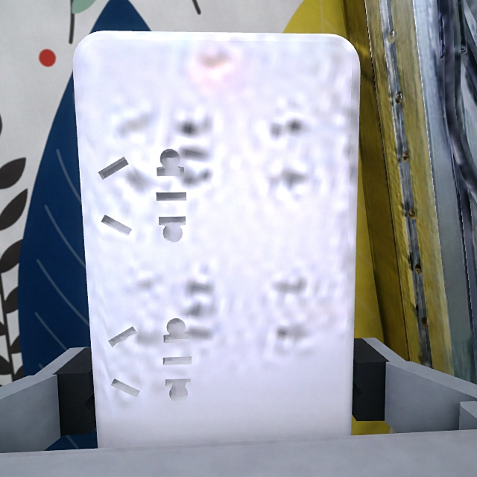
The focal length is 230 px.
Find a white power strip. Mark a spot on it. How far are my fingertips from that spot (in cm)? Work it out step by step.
Where the fingertips would meet: pixel (226, 359), depth ≈ 8.4 cm
White power strip: pixel (231, 272), depth ≈ 6.2 cm
Forward = object depth − fingertip depth = 6.2 − 8.4 = -2.2 cm
Right of the fingertips ≈ 0.2 cm
Down from the fingertips ≈ -3.5 cm
Straight-line distance = √(forward² + right² + down²) = √((-2.2)² + 0.2² + (-3.5)²) = 4.1 cm
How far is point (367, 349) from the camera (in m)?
0.074
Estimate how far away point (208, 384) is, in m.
0.064
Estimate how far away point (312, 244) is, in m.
0.062
